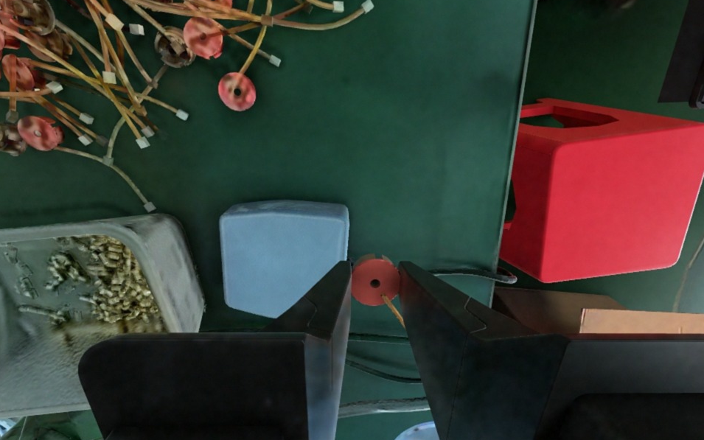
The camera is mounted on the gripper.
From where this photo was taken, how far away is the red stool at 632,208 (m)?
about 0.498 m
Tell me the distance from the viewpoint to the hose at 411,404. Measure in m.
about 0.199 m
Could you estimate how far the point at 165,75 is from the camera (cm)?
about 17.6 cm
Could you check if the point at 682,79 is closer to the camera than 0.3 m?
yes
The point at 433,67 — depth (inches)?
about 7.1 in
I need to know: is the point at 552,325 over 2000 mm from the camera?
no
